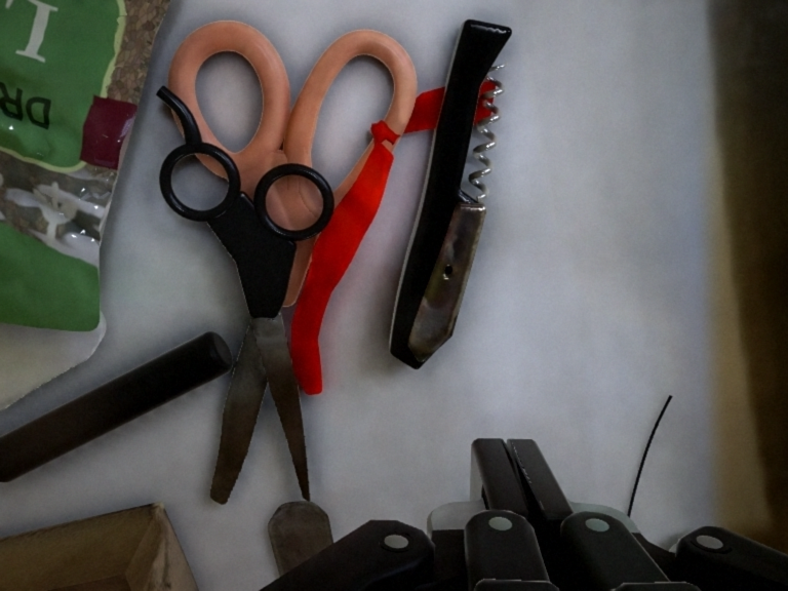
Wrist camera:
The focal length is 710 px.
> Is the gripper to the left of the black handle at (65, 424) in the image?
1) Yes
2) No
2
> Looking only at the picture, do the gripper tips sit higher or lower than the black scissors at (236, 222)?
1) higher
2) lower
2
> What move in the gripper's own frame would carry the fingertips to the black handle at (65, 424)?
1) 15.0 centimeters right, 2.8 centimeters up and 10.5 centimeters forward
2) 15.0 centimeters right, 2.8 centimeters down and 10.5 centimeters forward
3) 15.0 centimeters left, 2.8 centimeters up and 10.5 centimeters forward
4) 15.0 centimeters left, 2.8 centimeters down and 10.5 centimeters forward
4
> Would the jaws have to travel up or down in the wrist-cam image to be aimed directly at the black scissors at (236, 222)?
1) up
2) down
1
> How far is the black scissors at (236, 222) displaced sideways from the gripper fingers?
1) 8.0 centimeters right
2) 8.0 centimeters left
2
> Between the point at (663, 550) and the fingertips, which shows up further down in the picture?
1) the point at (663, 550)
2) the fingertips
1
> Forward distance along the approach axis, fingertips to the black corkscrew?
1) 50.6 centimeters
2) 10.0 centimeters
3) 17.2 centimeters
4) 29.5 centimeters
2
